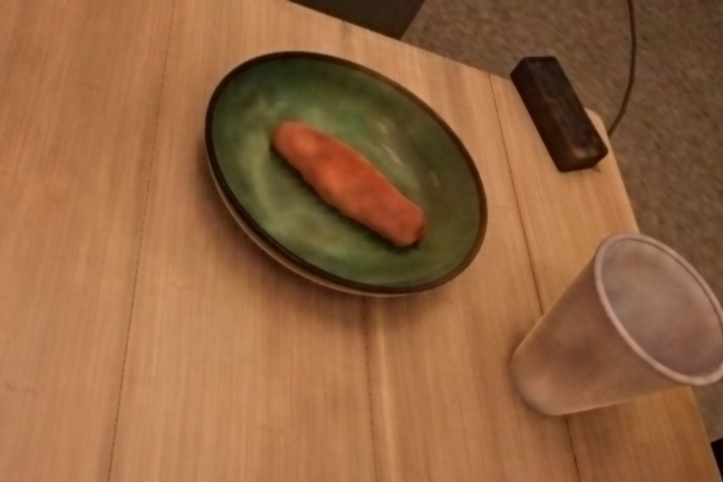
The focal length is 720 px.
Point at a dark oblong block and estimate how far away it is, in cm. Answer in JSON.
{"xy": [551, 114], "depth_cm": 67.7}
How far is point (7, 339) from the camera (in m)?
0.379
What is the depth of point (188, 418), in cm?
39.7
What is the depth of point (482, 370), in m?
0.504
